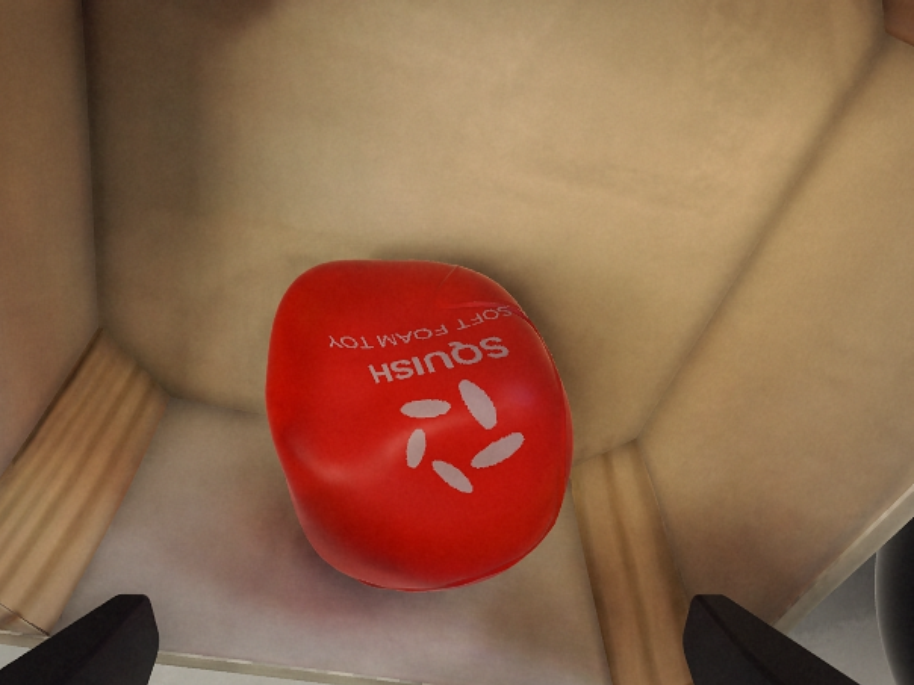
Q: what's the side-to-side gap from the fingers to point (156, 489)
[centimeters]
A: Left 5.3 cm.
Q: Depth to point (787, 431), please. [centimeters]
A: 11.2 cm.
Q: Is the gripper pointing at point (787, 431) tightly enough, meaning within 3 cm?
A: No.
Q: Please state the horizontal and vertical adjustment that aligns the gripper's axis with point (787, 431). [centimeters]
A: Right 6.0 cm, up 1.3 cm.
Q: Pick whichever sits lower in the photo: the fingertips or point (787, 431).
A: The fingertips.
